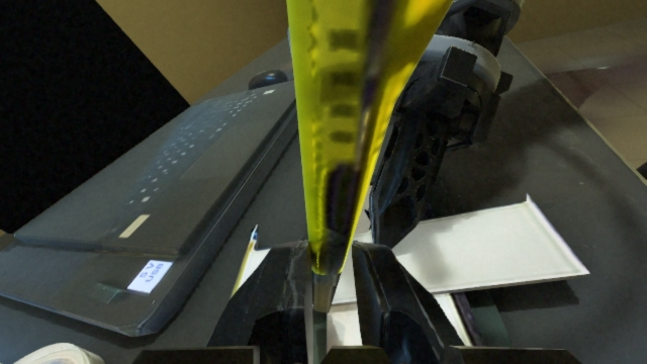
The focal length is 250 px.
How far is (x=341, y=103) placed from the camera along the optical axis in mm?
50

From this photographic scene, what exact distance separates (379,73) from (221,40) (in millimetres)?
1908

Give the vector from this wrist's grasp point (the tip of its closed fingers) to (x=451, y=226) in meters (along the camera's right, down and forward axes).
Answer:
(0.074, 0.001, 0.050)

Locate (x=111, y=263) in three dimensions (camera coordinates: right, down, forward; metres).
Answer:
(-0.180, 0.069, 0.215)

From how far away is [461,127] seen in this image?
136mm

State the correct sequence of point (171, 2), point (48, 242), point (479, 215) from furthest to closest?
point (171, 2) → point (48, 242) → point (479, 215)

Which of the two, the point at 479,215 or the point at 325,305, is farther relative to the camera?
the point at 479,215

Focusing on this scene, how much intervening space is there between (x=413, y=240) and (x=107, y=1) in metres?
1.495

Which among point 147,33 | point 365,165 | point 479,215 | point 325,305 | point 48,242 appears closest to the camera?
point 365,165

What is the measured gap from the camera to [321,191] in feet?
0.221

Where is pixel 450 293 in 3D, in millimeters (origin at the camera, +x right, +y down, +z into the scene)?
(64, 56, 127)

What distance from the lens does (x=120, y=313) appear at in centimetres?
17.0

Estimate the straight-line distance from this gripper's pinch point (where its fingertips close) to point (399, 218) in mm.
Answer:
59

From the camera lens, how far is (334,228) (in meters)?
0.078

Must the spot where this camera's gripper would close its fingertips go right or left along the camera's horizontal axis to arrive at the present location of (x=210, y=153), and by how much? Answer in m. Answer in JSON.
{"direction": "left", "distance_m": 0.140}

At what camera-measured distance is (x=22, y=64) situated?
1.072ft

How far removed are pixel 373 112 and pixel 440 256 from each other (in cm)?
11.8

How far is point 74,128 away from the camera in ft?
1.157

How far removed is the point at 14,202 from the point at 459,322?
0.455m

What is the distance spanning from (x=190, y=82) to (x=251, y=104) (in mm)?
1213

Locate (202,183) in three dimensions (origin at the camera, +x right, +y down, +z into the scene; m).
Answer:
(-0.122, 0.002, 0.257)

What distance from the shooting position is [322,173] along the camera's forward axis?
0.206ft

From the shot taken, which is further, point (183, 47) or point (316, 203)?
point (183, 47)

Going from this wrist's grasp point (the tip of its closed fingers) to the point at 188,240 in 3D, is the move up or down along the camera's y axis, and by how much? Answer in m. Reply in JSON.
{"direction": "down", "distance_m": 0.020}

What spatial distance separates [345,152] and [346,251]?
0.145 ft

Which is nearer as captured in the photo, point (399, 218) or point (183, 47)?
point (399, 218)

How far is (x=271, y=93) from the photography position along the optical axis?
0.433 meters
